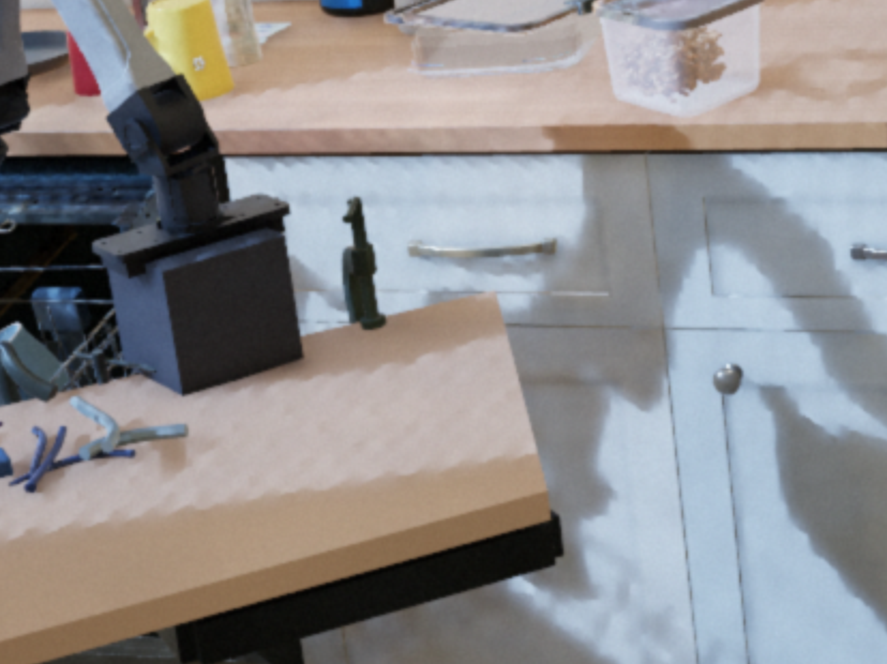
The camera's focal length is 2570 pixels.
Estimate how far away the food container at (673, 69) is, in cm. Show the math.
Actual size ~ 17.0 cm
Edges: (608, 70), (758, 58)
Size in pixels = sqrt((758 - 608)**2 + (70 - 58)**2) = 150 px
Depth = focal length * actual size / size in pixels = 2570 * 17.0 / 150 = 291.3 cm
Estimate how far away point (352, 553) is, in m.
2.171
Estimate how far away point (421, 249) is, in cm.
300.7
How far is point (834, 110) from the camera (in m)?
2.805
